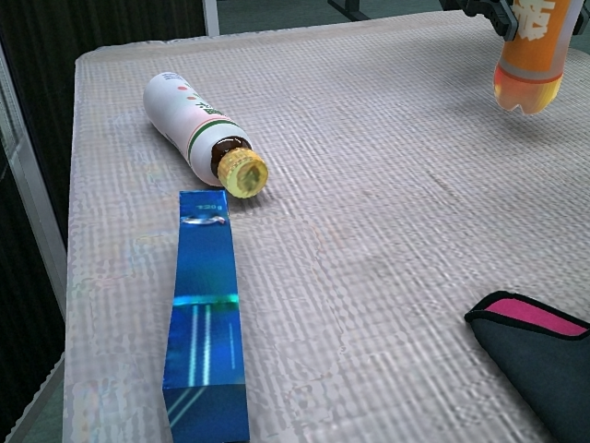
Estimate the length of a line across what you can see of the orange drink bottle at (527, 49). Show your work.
Actual span ≈ 6.0 cm
Opposite edges: (504, 43), (564, 60)
Apparent span = sqrt((564 - 504)^2 + (60 - 43)^2) = 62 px
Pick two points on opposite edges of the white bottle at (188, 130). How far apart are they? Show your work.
Actual span ≈ 5.4 cm
Opposite edges: (174, 145), (212, 107)
Apparent span = sqrt((212 - 174)^2 + (145 - 107)^2) = 54 px
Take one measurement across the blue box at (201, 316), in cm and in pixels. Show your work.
Actual span ≈ 4.0 cm
Opposite edges: (170, 319), (239, 314)
Apparent span = sqrt((239 - 170)^2 + (319 - 314)^2) = 69 px
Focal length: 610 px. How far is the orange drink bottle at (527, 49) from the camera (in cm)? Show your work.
Depth = focal length * actual span / apparent span = 610 * 6.0 / 62 = 59.0 cm
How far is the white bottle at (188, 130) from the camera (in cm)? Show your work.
Depth = focal length * actual span / apparent span = 610 * 5.4 / 54 = 61.0 cm
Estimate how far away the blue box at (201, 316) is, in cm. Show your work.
Depth = focal length * actual span / apparent span = 610 * 4.0 / 69 = 35.4 cm
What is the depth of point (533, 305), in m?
0.428
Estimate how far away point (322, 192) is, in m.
0.566
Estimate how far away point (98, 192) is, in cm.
57.1
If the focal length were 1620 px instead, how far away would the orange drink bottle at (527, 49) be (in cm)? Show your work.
Depth = focal length * actual span / apparent span = 1620 * 6.0 / 62 = 156.8 cm
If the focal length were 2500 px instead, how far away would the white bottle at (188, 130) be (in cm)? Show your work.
Depth = focal length * actual span / apparent span = 2500 * 5.4 / 54 = 250.0 cm
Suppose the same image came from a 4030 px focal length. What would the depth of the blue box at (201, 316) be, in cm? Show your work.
Depth = focal length * actual span / apparent span = 4030 * 4.0 / 69 = 233.6 cm
